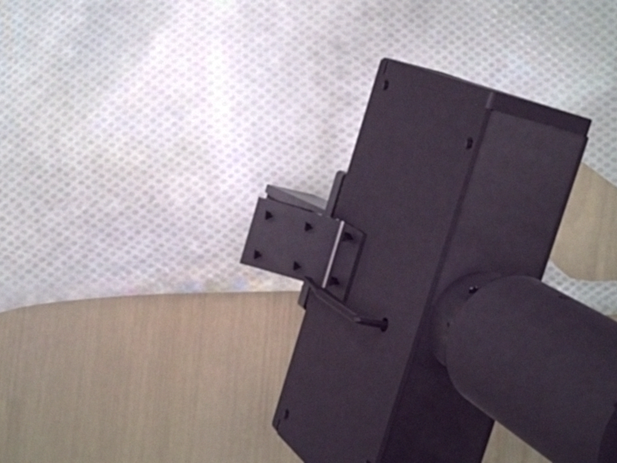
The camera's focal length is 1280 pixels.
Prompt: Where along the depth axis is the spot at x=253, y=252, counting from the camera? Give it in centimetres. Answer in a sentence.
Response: It's 49.6 cm away.

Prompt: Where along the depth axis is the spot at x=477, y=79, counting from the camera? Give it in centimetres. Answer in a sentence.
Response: It's 62.2 cm away.

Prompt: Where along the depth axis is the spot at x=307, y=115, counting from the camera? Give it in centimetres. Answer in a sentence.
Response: It's 60.7 cm away.

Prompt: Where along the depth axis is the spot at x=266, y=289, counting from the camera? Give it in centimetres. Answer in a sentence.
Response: It's 60.6 cm away.

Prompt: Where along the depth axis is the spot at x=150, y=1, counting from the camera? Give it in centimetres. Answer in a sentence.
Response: It's 61.2 cm away.

